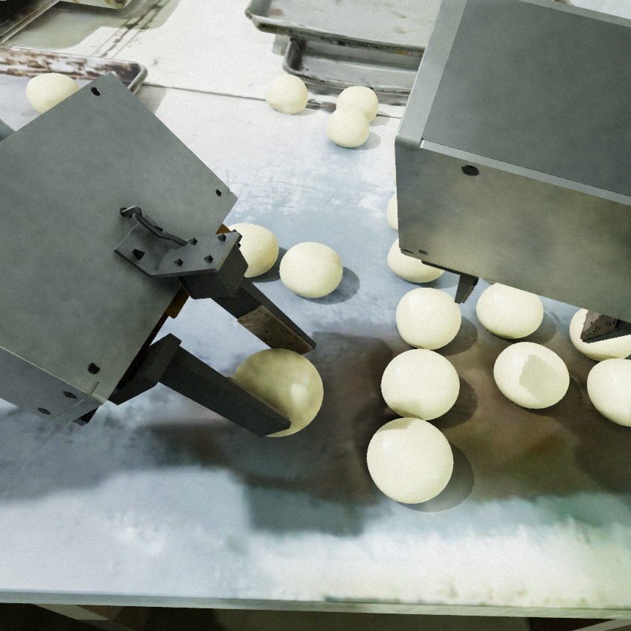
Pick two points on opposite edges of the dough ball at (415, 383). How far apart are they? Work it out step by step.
Physical size ≈ 5.9 cm
Endpoints: (382, 378), (458, 390)
Size in pixels = √((458 − 382)² + (390 − 378)²) = 77 px
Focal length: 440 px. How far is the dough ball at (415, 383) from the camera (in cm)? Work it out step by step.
Depth = focal length × physical size / size in pixels = 440 × 5.9 / 77 = 33.7 cm
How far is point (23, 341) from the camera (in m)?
0.15
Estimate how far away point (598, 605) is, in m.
0.28
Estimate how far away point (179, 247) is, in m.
0.21
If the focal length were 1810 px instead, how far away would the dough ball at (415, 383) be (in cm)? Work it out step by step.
Depth = focal length × physical size / size in pixels = 1810 × 5.9 / 77 = 138.7 cm
